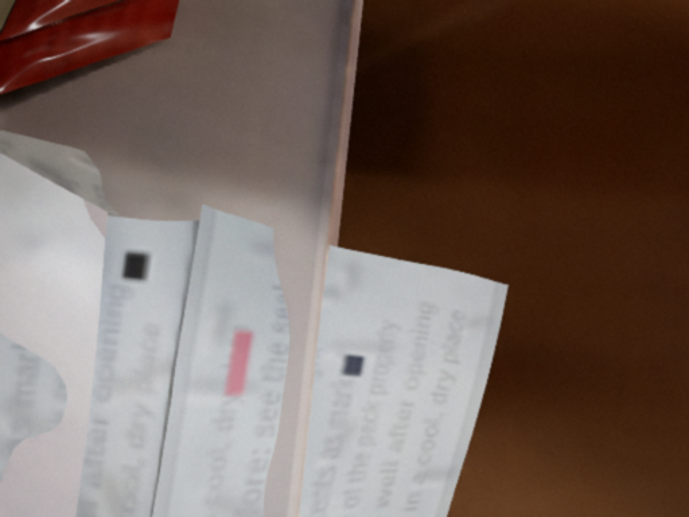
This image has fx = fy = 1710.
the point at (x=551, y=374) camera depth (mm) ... 498
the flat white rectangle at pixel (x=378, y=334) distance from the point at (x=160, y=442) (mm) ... 56
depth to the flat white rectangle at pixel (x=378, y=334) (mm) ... 362
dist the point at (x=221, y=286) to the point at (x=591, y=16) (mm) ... 254
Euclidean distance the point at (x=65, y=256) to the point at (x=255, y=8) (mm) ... 90
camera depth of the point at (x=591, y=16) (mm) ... 566
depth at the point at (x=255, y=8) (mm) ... 399
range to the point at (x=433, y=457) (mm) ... 356
